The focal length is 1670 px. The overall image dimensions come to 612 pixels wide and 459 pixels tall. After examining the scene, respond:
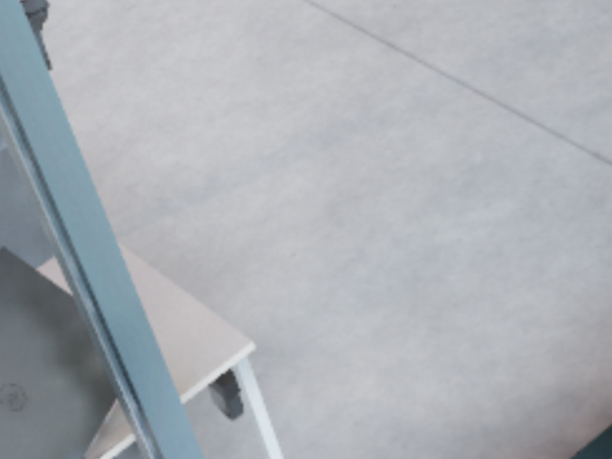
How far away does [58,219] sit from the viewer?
1.846 metres

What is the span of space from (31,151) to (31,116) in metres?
0.045

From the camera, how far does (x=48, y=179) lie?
1799 millimetres

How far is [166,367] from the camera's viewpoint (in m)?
2.034

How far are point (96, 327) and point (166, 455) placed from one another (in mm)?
228

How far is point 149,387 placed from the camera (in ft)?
6.660

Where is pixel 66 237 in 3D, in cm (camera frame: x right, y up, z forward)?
(-26.8, -0.8, 186.4)

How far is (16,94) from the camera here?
1726mm

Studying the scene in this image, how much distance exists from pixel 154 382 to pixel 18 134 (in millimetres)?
404

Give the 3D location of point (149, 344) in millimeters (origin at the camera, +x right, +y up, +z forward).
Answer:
(-188, -138, 1999)

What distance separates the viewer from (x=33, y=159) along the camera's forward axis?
5.863ft

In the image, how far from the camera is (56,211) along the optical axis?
183.6cm

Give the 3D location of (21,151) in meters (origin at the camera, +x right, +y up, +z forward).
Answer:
(-0.305, 0.083, 1.787)

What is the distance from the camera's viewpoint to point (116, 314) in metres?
1.945

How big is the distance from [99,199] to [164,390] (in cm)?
30.6

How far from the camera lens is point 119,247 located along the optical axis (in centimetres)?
190.3
